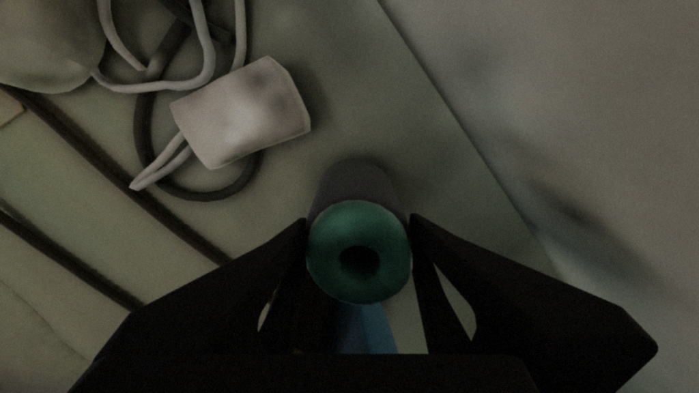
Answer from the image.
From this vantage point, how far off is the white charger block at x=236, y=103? 6.2 inches
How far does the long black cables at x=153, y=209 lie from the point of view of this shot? 7.9 inches
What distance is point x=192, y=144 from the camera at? 6.4 inches
